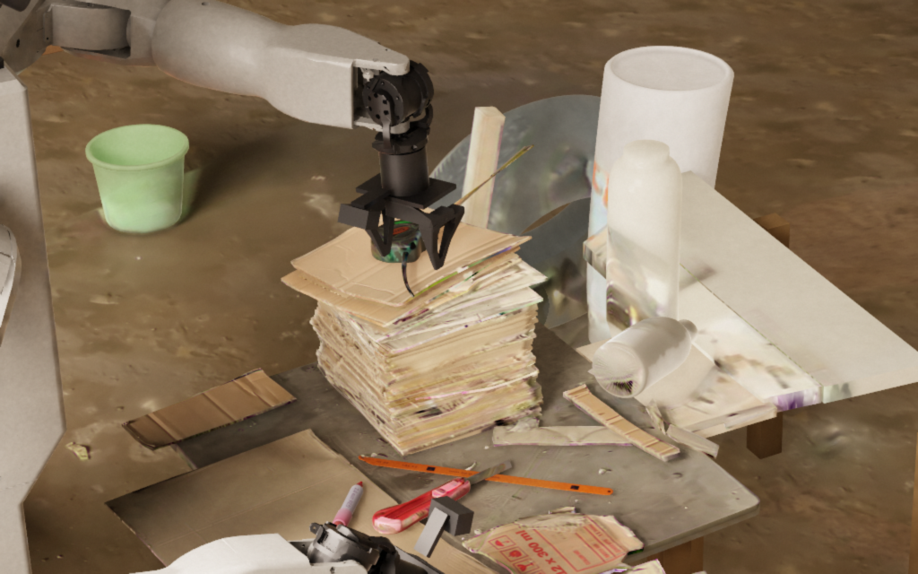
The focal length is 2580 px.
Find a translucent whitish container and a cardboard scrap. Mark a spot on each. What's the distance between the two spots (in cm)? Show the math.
Translucent whitish container: pixel (628, 301), depth ≈ 338.4 cm
Cardboard scrap: pixel (597, 436), depth ≈ 323.0 cm
Gap in the image plane ≈ 17.4 cm
Depth gap = 338.4 − 323.0 = 15.4 cm
Distance = √(gap in the image plane² + depth gap²) = √(17.4² + 15.4²) = 23.2 cm
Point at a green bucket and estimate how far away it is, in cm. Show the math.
Position in the image: (154, 184)
Opposite edges: (96, 178), (183, 178)
Size in pixels = 183 − 96 = 87 px
True size ≈ 15.9 cm
Depth = focal length × true size ÷ size in pixels = 2580 × 15.9 ÷ 87 = 471.5 cm
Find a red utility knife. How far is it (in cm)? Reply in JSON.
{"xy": [410, 517], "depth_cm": 305.7}
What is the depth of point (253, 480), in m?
3.16
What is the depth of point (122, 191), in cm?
468.6
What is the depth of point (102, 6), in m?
3.15
